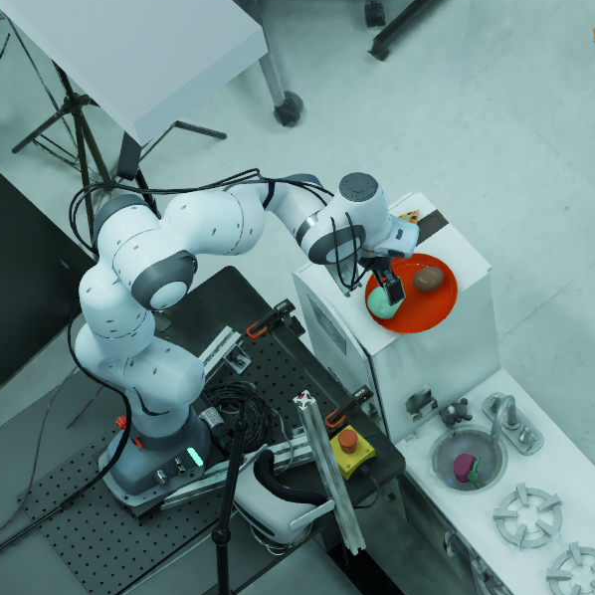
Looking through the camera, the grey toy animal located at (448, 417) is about 4.76 m away.
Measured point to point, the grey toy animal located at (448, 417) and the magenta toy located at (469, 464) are 0.11 m apart.
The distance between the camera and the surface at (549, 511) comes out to 4.64 m.
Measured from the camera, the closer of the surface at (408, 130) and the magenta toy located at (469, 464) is the magenta toy located at (469, 464).
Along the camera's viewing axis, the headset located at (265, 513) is 4.27 m out.
